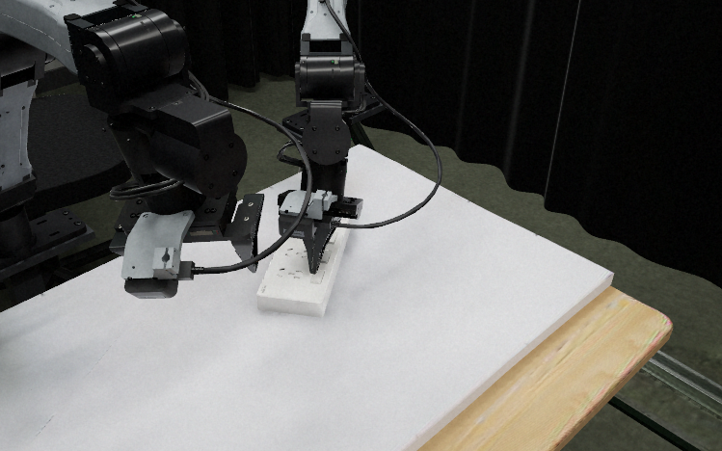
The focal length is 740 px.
<question>Where along the depth axis is the surface at <116, 111>, counting from the camera?</question>
<answer>About 60.1 cm.</answer>
<question>Using depth, how far is the surface at <8, 47> from the surface at <18, 105>?</question>
<answer>About 9.3 cm.</answer>
<question>Now find how far the surface at <116, 111> is from the surface at <22, 133>.</question>
<answer>About 34.3 cm.</answer>
<question>What's the camera depth reading for the surface at <18, 105>?</question>
<answer>About 82.9 cm.</answer>
<question>Depth of the surface at <67, 54> from the viewer?</question>
<answer>About 61.7 cm.</answer>
